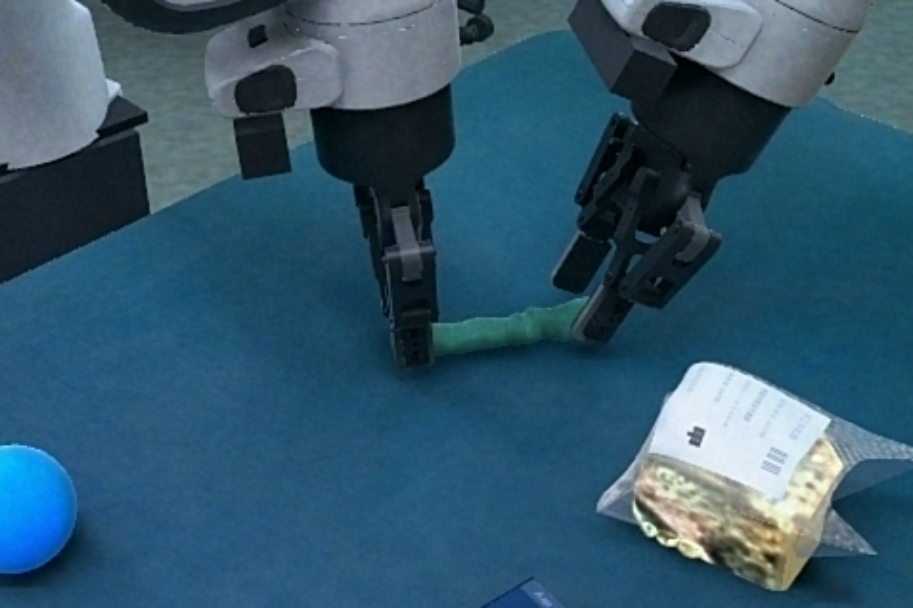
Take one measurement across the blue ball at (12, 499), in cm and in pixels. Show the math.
Physical size ~ 6.1 cm
Edge pixels: (12, 445), (12, 573)
Apparent size = 573 - 445 = 128 px
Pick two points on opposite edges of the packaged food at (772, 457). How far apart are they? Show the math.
Physical size ~ 9.0 cm
Edge pixels: (722, 567), (800, 398)
Apparent size = sqrt((800 - 722)**2 + (567 - 398)**2) = 186 px
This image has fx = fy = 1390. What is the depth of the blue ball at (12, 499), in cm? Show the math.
Distance from the camera = focal length * physical size / apparent size = 1390 * 6.1 / 128 = 66.2 cm
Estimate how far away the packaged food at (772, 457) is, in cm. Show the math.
Distance from the camera = focal length * physical size / apparent size = 1390 * 9.0 / 186 = 67.3 cm
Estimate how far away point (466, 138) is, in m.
1.05
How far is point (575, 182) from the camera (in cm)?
98.3
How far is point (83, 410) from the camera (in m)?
0.80
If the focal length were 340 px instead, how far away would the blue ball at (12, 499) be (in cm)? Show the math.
Distance from the camera = focal length * physical size / apparent size = 340 * 6.1 / 128 = 16.2 cm
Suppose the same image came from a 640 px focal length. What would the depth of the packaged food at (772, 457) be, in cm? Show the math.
Distance from the camera = focal length * physical size / apparent size = 640 * 9.0 / 186 = 31.0 cm
